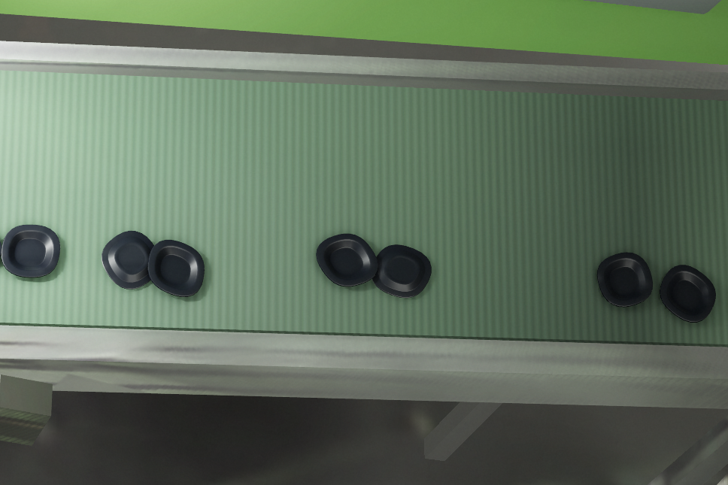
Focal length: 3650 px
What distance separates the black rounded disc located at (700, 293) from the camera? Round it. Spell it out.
Four hundred two centimetres
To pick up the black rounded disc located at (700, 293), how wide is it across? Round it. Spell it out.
Six centimetres
